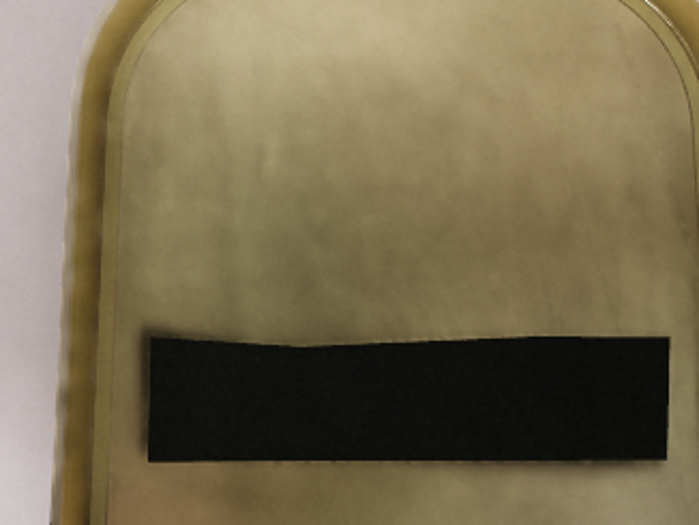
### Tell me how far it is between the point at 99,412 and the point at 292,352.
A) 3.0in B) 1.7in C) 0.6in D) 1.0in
C)

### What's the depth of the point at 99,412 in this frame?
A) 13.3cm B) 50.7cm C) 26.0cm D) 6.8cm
D)

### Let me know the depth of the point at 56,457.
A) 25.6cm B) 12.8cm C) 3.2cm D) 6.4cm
D)

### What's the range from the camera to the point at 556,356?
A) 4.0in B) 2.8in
B)

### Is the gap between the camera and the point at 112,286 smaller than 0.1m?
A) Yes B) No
A)

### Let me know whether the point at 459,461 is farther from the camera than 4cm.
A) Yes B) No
A)

